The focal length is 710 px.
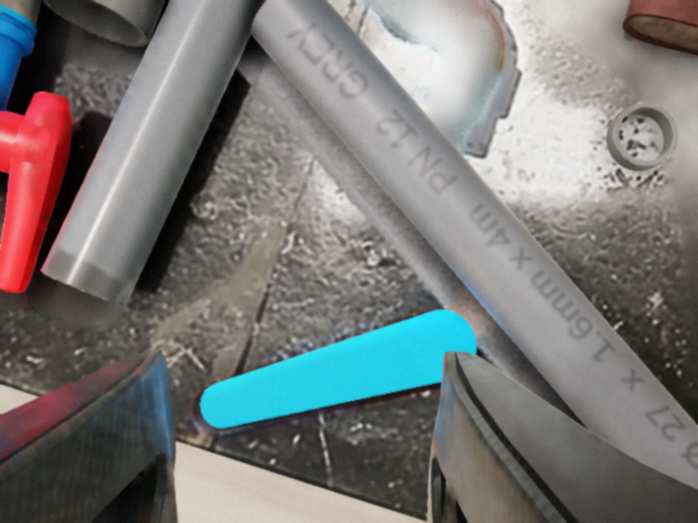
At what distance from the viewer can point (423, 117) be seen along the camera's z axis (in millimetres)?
221

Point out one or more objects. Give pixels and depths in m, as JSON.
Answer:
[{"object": "pipe ring", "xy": [673, 136], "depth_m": 0.237}, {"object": "bright blue flat stick", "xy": [375, 364], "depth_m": 0.230}, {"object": "long gray pipe", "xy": [363, 85], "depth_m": 0.217}]

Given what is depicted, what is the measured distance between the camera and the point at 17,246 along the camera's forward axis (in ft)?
0.723

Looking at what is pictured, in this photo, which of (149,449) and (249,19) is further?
(249,19)

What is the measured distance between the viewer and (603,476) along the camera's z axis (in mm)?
45

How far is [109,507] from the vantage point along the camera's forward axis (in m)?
0.073

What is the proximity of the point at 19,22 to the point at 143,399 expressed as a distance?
0.647 ft

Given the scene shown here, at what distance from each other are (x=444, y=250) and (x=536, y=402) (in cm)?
15.9

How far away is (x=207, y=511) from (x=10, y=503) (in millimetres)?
468

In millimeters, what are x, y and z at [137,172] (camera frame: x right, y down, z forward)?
(-63, -27, 214)

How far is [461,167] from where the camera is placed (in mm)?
217

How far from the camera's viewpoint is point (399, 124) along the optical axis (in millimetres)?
216

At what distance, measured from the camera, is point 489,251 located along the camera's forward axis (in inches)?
8.36

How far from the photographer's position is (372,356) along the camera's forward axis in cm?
23.0

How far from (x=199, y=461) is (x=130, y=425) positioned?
443mm

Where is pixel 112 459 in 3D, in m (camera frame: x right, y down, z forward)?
(-0.020, 0.017, 0.062)
